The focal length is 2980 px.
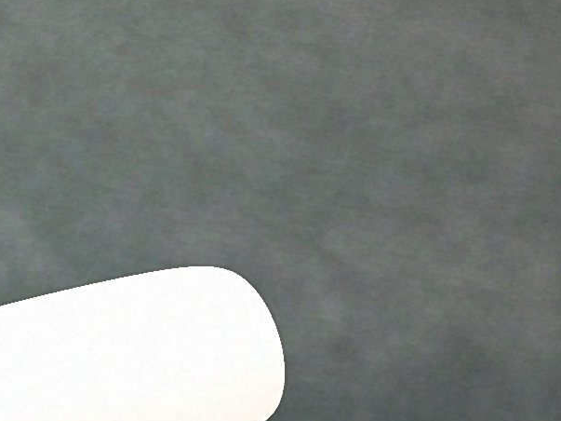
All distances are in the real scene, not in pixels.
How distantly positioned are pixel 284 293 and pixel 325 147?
64 millimetres

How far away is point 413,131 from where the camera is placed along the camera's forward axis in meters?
0.76

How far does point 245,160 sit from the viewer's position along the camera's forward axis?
2.424 feet

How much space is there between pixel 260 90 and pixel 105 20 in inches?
2.05

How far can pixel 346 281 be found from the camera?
0.70 metres

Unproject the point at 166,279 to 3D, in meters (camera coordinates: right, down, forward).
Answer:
(-0.024, 0.015, 0.631)

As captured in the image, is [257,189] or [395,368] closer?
[395,368]

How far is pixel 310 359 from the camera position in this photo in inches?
26.49

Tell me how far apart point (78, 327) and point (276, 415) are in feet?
0.20

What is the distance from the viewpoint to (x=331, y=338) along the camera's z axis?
26.77 inches

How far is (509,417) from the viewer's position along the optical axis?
660 millimetres

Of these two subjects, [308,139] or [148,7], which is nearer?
[308,139]

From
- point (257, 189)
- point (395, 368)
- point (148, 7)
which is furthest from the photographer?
point (148, 7)

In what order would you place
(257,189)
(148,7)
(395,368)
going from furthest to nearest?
(148,7), (257,189), (395,368)

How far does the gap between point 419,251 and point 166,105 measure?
0.09m

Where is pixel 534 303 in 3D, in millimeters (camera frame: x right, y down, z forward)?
(59, 22, 696)

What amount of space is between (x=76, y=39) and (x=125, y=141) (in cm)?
5.0

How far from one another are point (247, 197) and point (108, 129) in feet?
0.15

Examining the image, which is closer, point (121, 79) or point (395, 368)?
point (395, 368)

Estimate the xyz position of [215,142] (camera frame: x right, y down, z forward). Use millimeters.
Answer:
(-16, -17, 745)

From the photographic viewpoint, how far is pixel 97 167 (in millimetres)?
732

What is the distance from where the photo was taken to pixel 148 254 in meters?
0.70

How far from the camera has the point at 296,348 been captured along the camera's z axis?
67.6cm
